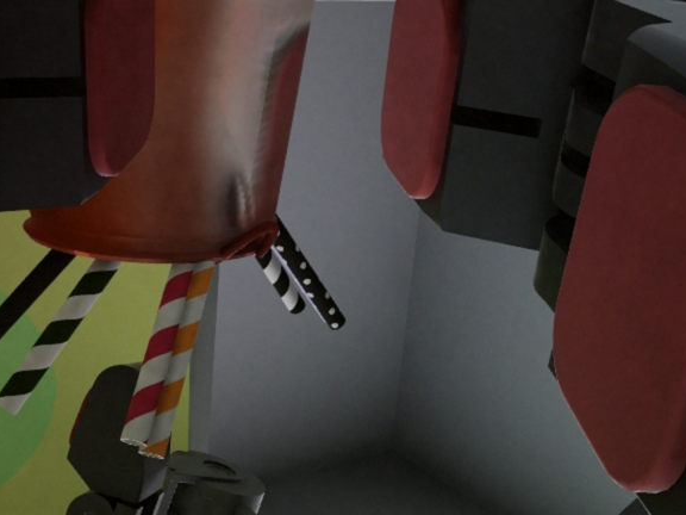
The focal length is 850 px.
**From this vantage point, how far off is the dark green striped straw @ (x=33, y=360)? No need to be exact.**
The dark green striped straw @ (x=33, y=360) has a depth from the camera of 0.30 meters.

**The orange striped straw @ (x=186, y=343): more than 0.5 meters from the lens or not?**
No.

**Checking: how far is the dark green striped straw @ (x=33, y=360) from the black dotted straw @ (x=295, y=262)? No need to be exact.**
Measured in 3D, the distance from the dark green striped straw @ (x=33, y=360) to the black dotted straw @ (x=295, y=262) is 0.13 meters.

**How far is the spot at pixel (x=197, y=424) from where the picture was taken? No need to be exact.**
The estimated depth of the spot at pixel (x=197, y=424) from the camera is 0.86 meters.

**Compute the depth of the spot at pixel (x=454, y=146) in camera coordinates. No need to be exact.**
The spot at pixel (x=454, y=146) has a depth from the camera of 0.13 meters.

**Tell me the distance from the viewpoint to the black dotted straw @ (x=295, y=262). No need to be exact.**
The z-distance from the camera to the black dotted straw @ (x=295, y=262) is 0.38 meters.

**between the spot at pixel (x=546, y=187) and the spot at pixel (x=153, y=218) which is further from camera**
Between the spot at pixel (x=546, y=187) and the spot at pixel (x=153, y=218), the greater distance from the camera belongs to the spot at pixel (x=153, y=218).

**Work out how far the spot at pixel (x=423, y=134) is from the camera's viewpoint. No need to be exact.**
The spot at pixel (x=423, y=134) sits 0.13 meters from the camera.

